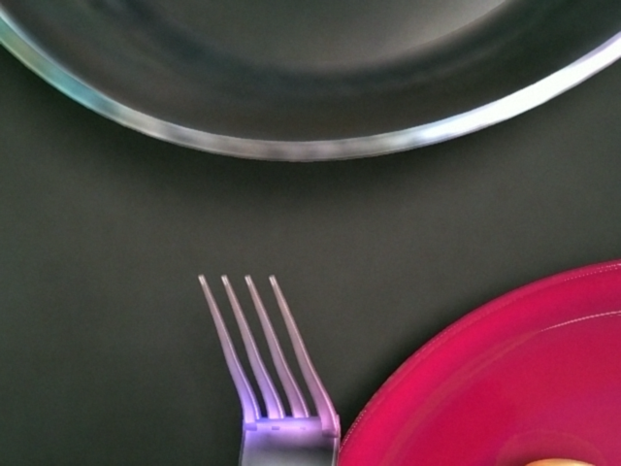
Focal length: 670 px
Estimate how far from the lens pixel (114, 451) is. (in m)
0.204 m.
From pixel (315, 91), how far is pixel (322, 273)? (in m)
0.052 m.
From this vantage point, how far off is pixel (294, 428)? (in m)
0.154 m.
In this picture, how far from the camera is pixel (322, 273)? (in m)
0.193 m.
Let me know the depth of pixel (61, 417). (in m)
0.208 m.
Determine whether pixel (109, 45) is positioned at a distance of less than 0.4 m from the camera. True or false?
True.
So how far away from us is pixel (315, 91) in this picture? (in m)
0.190 m.
